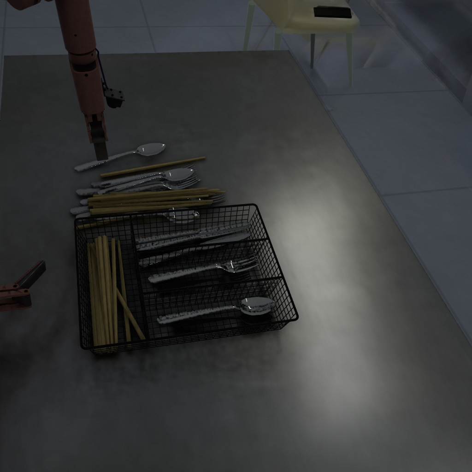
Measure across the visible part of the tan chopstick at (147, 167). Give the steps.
True span ≈ 22.2 cm
Endpoints: (100, 176), (205, 157)
Span in the image = √((205 − 100)² + (176 − 157)²) = 107 px
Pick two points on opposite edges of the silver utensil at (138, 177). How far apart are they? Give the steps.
True span ≈ 12.5 cm
Endpoints: (101, 185), (164, 172)
Span in the image = √((164 − 101)² + (185 − 172)²) = 64 px
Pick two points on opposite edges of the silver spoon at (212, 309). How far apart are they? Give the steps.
True span ≈ 17.8 cm
Endpoints: (166, 314), (276, 304)
Span in the image = √((276 − 166)² + (314 − 304)²) = 110 px
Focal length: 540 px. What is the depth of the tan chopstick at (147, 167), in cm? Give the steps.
Distance = focal length × true span / span in the image = 540 × 22.2 / 107 = 112.0 cm
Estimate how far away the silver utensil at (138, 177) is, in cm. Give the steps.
Distance = focal length × true span / span in the image = 540 × 12.5 / 64 = 105.5 cm
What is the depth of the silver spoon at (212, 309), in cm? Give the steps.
Distance = focal length × true span / span in the image = 540 × 17.8 / 110 = 87.4 cm
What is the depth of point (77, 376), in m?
0.777
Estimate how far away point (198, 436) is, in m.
0.736
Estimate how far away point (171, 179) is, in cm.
107.4
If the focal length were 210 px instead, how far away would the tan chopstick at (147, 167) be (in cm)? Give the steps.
Distance = focal length × true span / span in the image = 210 × 22.2 / 107 = 43.6 cm
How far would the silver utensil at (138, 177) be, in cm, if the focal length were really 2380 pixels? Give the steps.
Distance = focal length × true span / span in the image = 2380 × 12.5 / 64 = 464.8 cm
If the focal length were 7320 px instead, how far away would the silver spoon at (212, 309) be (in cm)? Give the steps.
Distance = focal length × true span / span in the image = 7320 × 17.8 / 110 = 1184.5 cm
